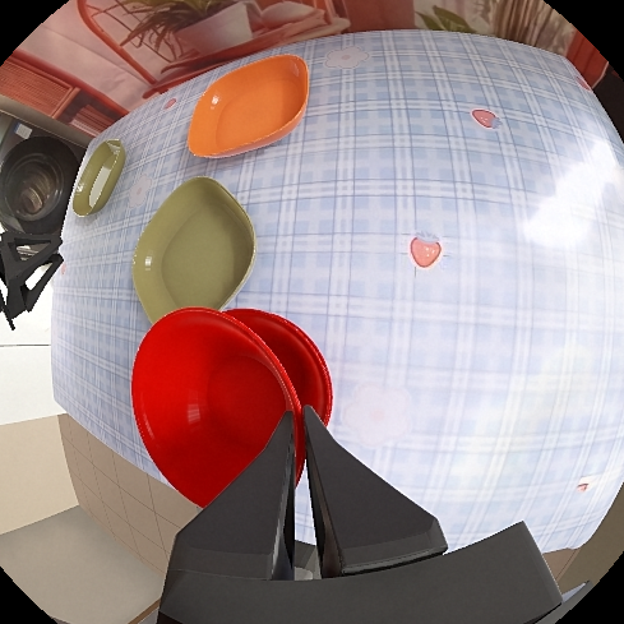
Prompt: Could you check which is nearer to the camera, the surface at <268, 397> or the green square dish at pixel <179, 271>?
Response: surface at <268, 397>

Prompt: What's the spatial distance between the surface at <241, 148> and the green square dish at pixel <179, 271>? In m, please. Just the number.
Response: 0.141

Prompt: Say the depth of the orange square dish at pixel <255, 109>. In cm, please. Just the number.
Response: 24.9

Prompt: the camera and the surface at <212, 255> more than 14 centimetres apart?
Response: Yes.

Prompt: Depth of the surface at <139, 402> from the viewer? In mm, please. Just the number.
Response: 134

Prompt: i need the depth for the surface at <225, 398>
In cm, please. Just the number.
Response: 16.0

